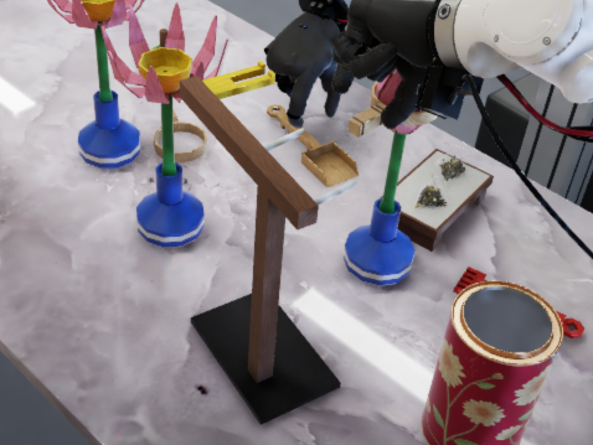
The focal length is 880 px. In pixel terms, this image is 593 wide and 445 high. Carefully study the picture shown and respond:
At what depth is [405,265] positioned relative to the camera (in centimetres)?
106.6

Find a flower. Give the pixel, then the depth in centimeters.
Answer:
(165, 81), 94.8 centimeters

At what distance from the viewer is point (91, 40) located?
1.455 m

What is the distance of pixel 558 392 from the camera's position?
977 millimetres

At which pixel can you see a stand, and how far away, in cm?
(237, 331), 99.8 cm

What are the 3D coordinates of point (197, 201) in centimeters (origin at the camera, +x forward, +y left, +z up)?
(111.9, 12.6, 2.7)

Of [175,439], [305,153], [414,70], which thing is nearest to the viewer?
[414,70]

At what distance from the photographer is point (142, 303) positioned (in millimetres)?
1031

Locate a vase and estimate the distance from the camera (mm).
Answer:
(117, 135), 1192 mm

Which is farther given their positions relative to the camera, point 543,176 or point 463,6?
point 543,176

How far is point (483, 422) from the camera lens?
83.9 centimetres

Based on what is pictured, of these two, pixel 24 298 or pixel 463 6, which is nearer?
pixel 463 6

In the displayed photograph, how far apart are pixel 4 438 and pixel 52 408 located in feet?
0.357

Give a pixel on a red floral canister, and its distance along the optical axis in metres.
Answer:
[494, 404], 0.820 metres

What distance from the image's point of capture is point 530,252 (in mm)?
1143

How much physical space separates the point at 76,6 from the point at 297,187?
0.427m

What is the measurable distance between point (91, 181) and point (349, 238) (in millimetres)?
364

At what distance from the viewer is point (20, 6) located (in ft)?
4.992

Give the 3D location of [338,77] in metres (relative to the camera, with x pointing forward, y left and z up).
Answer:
(0.879, -0.041, 0.145)

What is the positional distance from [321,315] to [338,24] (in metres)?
0.438

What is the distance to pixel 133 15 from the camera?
98.2 centimetres
